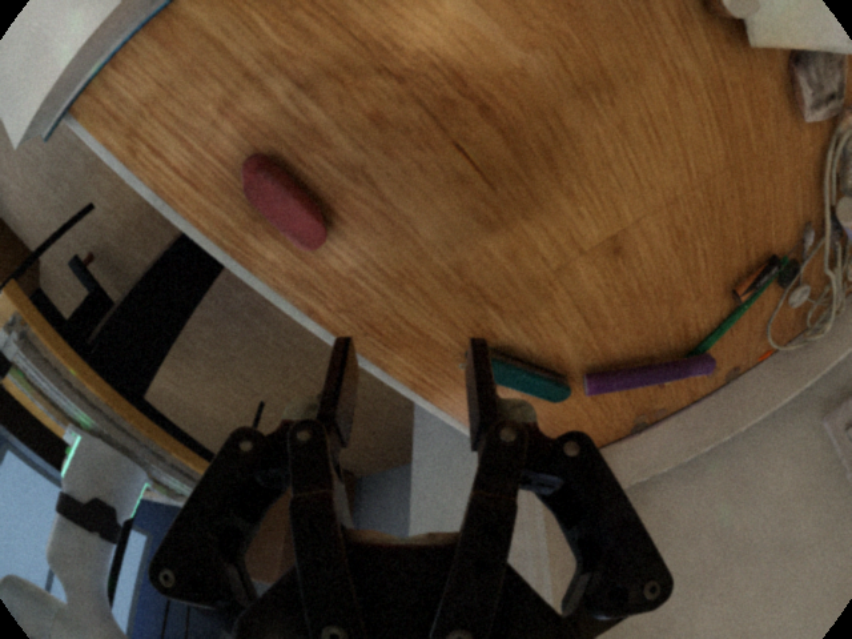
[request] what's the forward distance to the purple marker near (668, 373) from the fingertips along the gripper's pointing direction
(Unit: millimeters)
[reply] 47 mm.
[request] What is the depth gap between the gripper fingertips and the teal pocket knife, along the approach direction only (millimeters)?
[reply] 56 mm.
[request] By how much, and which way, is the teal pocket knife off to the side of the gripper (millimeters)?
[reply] Right: 89 mm.
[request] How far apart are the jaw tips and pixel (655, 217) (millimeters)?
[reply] 155 mm.
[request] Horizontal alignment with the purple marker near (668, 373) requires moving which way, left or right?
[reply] Right.
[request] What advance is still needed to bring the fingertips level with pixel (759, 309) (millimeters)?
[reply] 65 mm.
